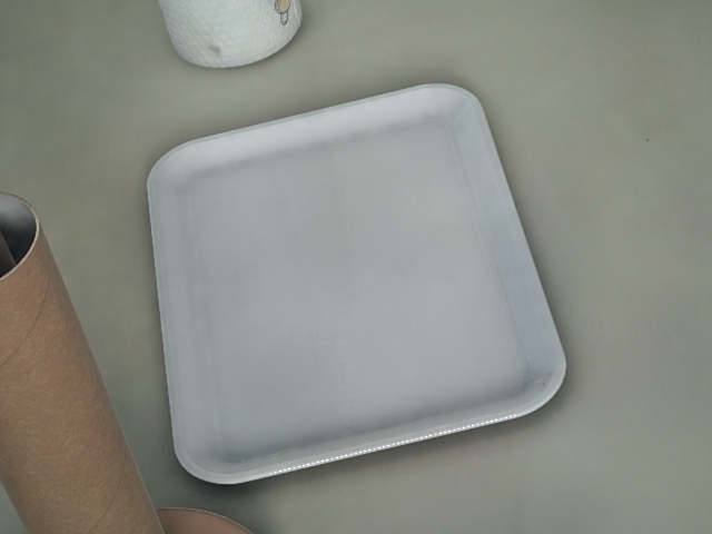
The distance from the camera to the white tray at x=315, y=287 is thirty-seven inches.
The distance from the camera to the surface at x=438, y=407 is thirty-four inches.
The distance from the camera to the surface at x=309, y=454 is thirty-four inches.
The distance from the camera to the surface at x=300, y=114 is forty-two inches.
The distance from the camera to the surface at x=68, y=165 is forty-two inches.
